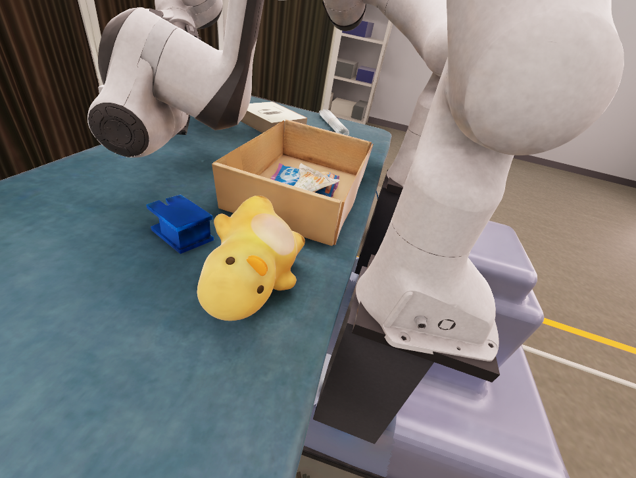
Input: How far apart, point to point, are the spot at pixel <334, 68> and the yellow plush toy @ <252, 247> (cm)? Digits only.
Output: 140.8
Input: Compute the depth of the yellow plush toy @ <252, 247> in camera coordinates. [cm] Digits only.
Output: 37.8
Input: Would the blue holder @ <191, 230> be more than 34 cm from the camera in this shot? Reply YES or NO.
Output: YES
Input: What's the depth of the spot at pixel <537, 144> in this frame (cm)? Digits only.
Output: 22.0
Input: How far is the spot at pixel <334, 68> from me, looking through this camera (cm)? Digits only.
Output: 148.3
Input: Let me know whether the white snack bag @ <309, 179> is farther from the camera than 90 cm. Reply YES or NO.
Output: NO
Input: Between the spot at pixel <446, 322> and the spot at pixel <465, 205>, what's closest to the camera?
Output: spot at pixel <465, 205>
